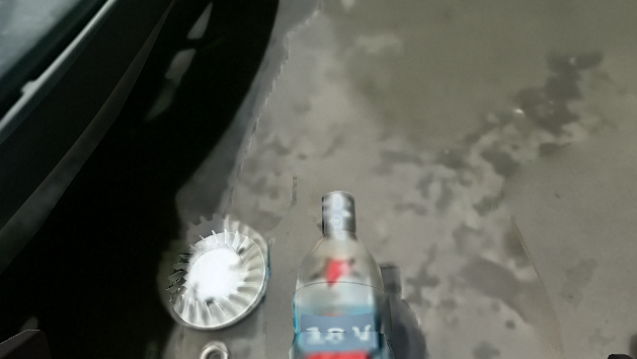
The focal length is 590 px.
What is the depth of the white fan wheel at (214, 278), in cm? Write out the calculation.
Actual span ≈ 11.5 cm
Endpoints: (178, 315), (252, 241)
Apparent span = sqrt((252 - 178)^2 + (315 - 241)^2) = 105 px
Distance = focal length * actual span / apparent span = 590 * 11.5 / 105 = 64.6 cm
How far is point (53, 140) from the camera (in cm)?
40.9
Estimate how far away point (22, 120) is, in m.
0.379
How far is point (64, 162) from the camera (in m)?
0.524
